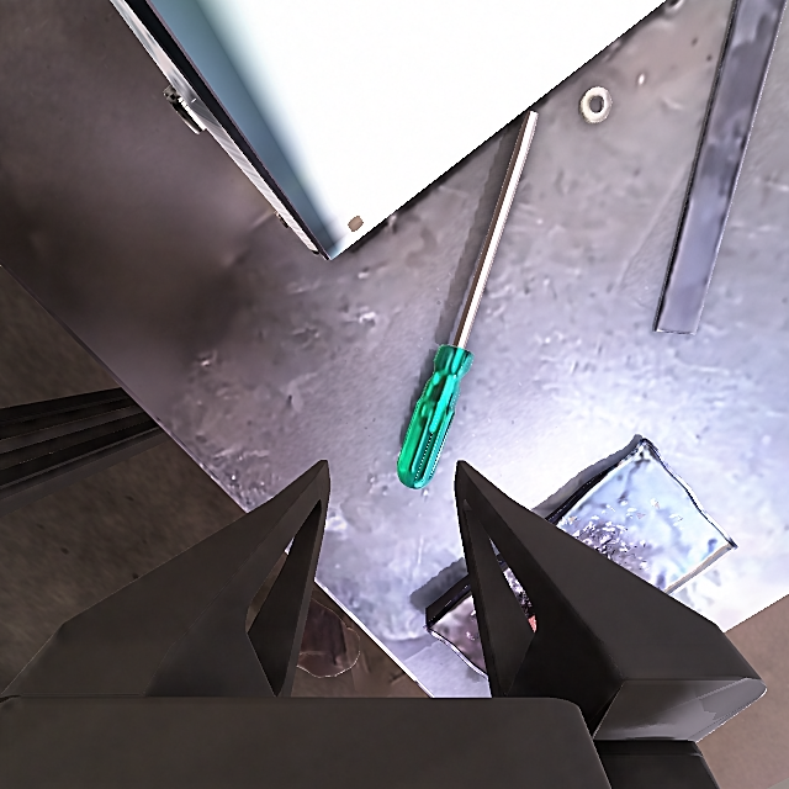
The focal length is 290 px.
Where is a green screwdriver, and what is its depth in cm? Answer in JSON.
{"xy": [416, 449], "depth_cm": 17.9}
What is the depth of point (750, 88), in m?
0.165
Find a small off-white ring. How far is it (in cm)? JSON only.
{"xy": [592, 120], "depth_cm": 16.6}
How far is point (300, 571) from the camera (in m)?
0.090
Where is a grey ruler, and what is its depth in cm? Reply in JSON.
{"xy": [739, 63], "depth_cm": 16.3}
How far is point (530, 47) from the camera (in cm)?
11.3
